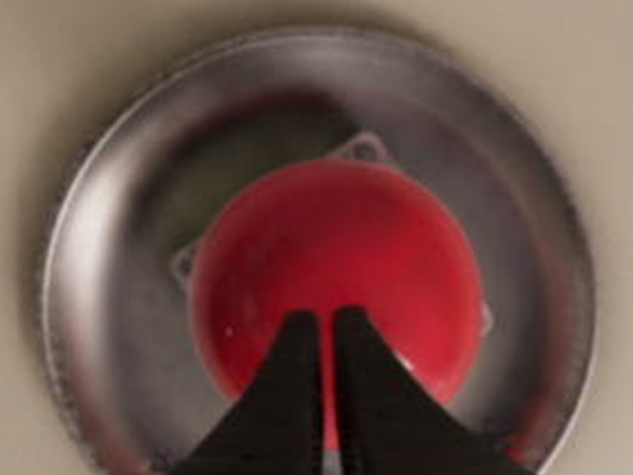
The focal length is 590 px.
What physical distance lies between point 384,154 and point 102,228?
107 mm

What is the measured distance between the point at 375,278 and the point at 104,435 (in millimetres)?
135

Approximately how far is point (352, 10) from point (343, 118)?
0.039 metres

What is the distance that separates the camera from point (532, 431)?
222 mm

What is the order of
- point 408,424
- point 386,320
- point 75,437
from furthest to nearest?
1. point 75,437
2. point 386,320
3. point 408,424

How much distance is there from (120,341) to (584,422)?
18.4 centimetres

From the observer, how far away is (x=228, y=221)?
0.549 ft

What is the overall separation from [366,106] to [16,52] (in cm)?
13.0

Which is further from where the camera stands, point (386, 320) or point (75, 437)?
point (75, 437)

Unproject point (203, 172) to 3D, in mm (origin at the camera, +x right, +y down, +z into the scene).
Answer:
(-42, -24, 223)

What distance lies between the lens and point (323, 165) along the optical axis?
17.1 centimetres

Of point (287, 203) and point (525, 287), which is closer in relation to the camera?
point (287, 203)

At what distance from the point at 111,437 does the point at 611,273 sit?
7.89 inches

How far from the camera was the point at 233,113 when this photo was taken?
0.219m

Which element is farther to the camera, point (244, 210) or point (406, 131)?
point (406, 131)

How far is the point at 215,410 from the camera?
23.2cm

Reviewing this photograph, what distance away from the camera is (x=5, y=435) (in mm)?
233

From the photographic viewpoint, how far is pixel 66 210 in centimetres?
20.9

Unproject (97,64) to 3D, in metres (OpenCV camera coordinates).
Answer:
(-0.081, -0.064, 0.221)

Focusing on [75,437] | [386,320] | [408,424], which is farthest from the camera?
[75,437]

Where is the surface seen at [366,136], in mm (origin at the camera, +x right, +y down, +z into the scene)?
(16, -34, 199)

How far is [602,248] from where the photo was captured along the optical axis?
0.227m

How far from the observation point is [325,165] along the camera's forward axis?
0.171m
